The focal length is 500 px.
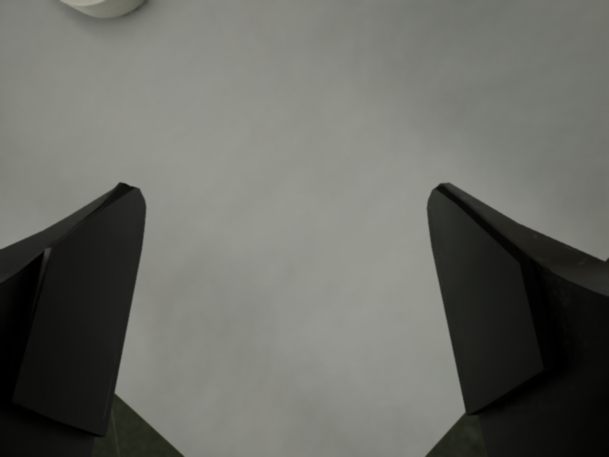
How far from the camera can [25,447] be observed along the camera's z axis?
0.299 feet

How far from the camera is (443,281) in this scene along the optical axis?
14.0 centimetres

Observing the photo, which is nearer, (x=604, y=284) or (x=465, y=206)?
(x=604, y=284)

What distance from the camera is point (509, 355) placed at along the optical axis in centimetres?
9.9

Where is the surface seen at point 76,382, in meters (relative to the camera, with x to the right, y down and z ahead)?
(-0.048, 0.033, 0.106)

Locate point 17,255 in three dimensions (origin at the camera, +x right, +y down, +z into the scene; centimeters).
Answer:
(-5.5, 0.5, 9.5)

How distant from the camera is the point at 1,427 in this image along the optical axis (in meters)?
0.083

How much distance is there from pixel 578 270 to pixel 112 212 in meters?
0.104

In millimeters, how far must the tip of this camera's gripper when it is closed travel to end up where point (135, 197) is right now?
43

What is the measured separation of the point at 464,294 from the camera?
124 millimetres

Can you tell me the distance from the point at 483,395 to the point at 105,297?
9.3cm

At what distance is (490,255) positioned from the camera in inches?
4.18

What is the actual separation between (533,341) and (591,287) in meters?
0.017

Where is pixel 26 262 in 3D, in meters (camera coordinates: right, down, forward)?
(-0.052, 0.006, 0.092)

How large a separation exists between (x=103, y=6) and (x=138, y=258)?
28.4 cm

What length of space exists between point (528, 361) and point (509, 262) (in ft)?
0.061

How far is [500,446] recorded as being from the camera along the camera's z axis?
114 mm

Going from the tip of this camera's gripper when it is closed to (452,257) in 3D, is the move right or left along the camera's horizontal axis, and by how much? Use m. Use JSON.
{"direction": "right", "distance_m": 0.045}

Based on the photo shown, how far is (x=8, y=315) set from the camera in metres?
0.085

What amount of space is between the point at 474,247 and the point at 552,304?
0.099 ft

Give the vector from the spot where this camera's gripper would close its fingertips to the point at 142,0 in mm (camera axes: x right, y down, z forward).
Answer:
(-114, -155, 224)

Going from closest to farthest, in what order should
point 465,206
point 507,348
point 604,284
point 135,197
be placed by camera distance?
point 604,284 < point 507,348 < point 465,206 < point 135,197

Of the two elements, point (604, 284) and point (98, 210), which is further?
point (98, 210)

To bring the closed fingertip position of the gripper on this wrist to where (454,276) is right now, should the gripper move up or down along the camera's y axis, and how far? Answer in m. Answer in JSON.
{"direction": "down", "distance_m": 0.026}

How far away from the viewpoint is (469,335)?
0.401 ft

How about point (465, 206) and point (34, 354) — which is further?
point (465, 206)

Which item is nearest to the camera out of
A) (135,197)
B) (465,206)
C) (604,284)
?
(604,284)
